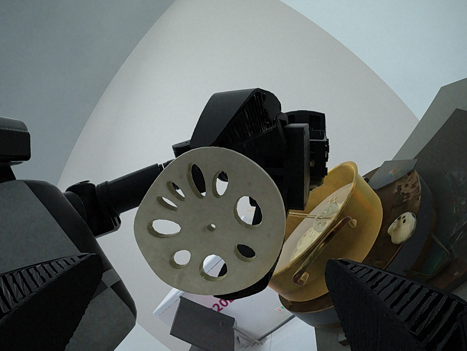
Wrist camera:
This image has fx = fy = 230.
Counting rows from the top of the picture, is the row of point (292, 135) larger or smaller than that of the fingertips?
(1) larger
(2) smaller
2

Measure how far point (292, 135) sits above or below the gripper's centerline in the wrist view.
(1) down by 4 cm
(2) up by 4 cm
2

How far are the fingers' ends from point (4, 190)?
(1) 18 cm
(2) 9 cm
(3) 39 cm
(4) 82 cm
3

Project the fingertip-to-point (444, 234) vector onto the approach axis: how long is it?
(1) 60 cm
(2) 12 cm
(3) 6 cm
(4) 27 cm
2

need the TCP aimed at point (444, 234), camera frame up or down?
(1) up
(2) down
2

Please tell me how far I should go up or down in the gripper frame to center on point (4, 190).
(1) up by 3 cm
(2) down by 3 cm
2

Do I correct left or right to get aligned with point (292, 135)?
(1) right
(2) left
1

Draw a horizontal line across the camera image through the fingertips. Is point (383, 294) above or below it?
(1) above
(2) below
2

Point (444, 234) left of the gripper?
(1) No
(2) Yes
1

